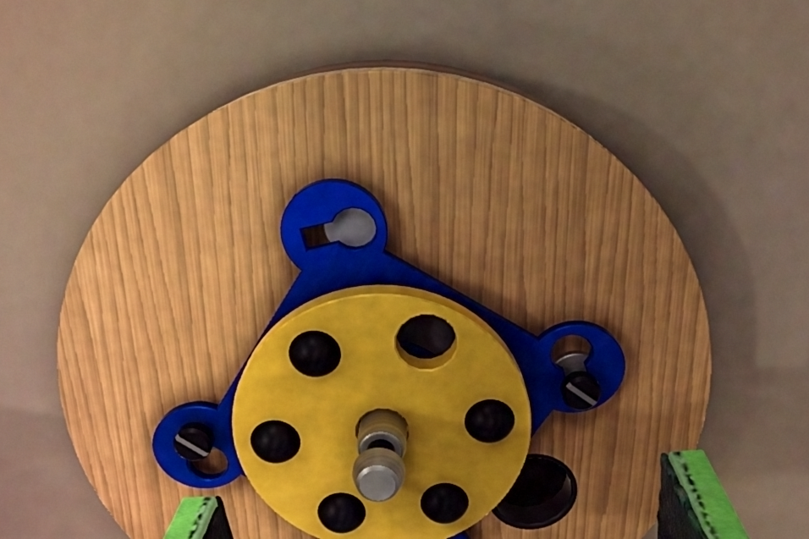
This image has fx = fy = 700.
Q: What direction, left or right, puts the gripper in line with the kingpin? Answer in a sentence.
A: Aligning the TCP with the kingpin requires a shift to the left.
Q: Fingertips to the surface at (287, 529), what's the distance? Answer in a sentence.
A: The distance from the fingertips to the surface at (287, 529) is 2.9 inches.
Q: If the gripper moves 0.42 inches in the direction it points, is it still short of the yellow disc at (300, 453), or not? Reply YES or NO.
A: YES
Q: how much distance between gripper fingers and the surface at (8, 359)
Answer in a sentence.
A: Distance from the claw tips to the surface at (8, 359) is estimated at 5.8 inches.
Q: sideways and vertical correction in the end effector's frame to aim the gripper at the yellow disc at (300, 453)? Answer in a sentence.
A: To center the yellow disc at (300, 453) on the tool axis, the gripper moves 1.4 inches to the left and 0.5 inches down.
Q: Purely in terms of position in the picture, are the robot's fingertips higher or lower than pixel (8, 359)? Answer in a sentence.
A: The robot's fingertips are lower in the picture.
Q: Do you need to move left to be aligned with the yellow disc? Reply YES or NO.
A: YES
